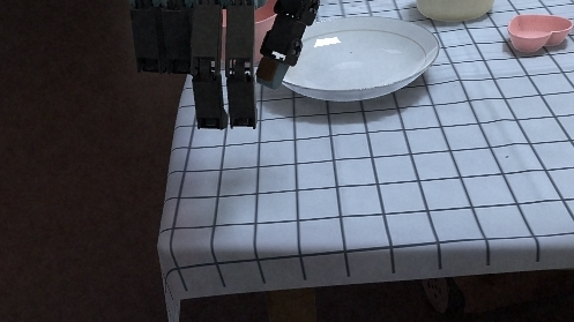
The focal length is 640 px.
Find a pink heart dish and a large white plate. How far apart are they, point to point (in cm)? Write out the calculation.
Pink heart dish: at (524, 30), depth: about 79.2 cm
Large white plate: at (386, 64), depth: about 76.6 cm
Gap across the image: about 18.3 cm
Depth gap = 79.2 - 76.6 = 2.6 cm
Distance = sqrt(gap across the image^2 + depth gap^2) = sqrt(18.3^2 + 2.6^2) = 18.5 cm
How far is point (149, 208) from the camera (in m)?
1.848
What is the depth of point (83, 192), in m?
1.952
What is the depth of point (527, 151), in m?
0.608
